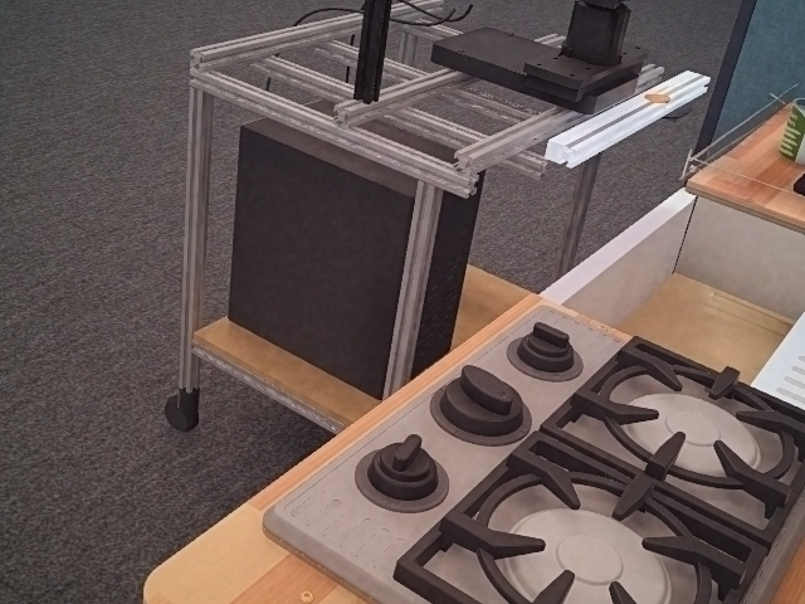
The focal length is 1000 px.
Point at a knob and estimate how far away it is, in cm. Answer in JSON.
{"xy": [476, 398], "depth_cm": 55.4}
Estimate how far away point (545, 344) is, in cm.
61.5
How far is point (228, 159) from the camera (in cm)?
214.7
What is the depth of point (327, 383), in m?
1.20
